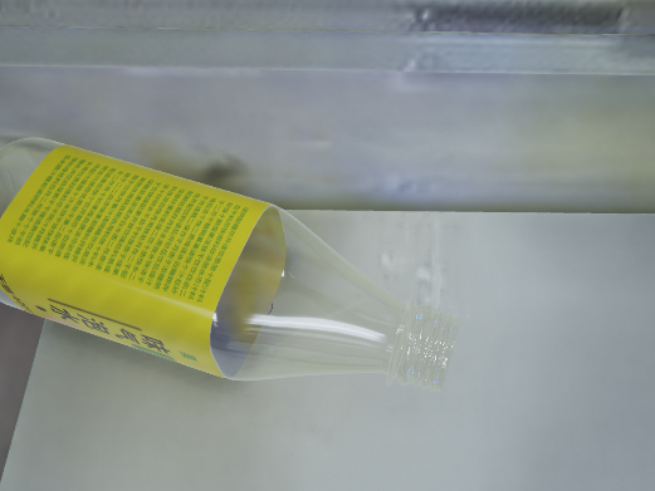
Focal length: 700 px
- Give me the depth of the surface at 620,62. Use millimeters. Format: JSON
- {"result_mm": 227}
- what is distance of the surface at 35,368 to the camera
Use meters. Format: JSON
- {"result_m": 0.273}
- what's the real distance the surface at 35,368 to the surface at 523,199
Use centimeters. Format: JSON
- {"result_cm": 21.3}
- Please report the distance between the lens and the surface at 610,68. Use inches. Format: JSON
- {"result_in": 9.1}
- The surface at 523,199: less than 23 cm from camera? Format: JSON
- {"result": false}
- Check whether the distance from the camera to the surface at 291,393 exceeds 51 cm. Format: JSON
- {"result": false}
